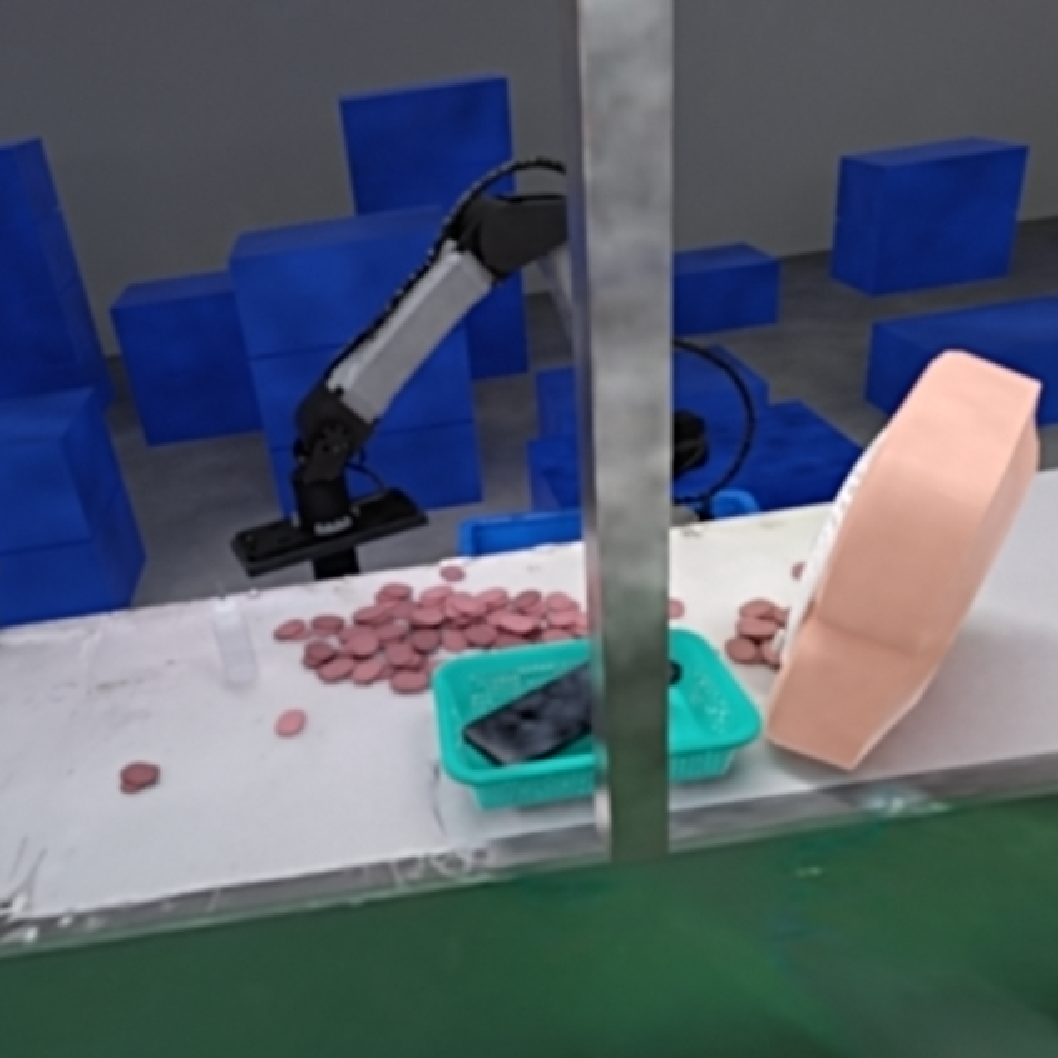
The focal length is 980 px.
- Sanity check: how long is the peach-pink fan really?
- approximately 283 mm
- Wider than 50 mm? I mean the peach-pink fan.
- yes
